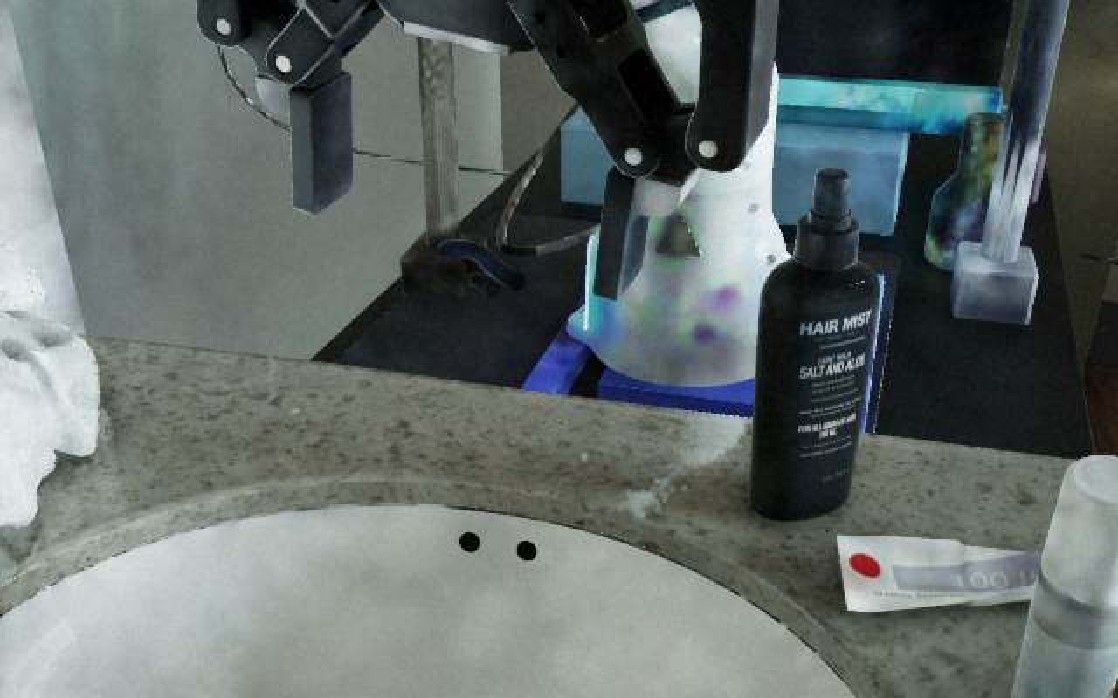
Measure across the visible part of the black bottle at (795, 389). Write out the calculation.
Real size ~ 5.4 cm
Edges: (755, 387), (866, 393)
Apparent size = sqrt((866 - 755)**2 + (393 - 387)**2) = 111 px
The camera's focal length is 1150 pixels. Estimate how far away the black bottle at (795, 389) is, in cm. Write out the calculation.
Distance = focal length * real size / apparent size = 1150 * 5.4 / 111 = 55.9 cm
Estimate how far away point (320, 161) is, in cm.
32.4
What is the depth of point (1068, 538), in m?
0.394
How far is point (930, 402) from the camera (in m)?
0.888
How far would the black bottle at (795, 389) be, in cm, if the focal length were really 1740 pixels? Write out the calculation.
Distance = focal length * real size / apparent size = 1740 * 5.4 / 111 = 84.6 cm
